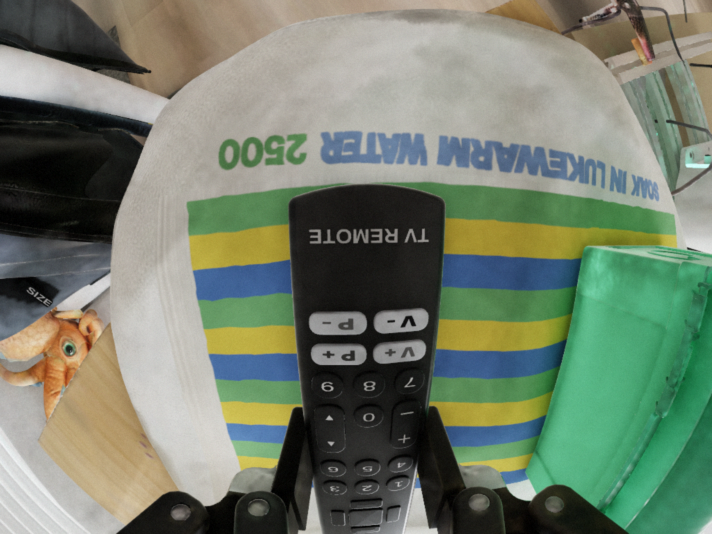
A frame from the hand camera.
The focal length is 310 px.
### What's the difference between how far the point at (215, 170) is and how far the black remote at (389, 340) is from the camera?
(a) 2.1cm (b) 3.6cm
a

### which one closer to camera, the point at (23, 236) or the point at (44, 338)?
(a) the point at (23, 236) (b) the point at (44, 338)
a

### Hey, which is nearer the camera, the point at (131, 78) or the point at (331, 237)?
(a) the point at (331, 237) (b) the point at (131, 78)
a

### The point at (398, 423) is it farther from camera than the point at (37, 400)?
(a) No (b) Yes
a

### Measure how far the black remote at (389, 340) and the point at (37, 400) are from each other.
(a) 113.8cm (b) 53.7cm
a

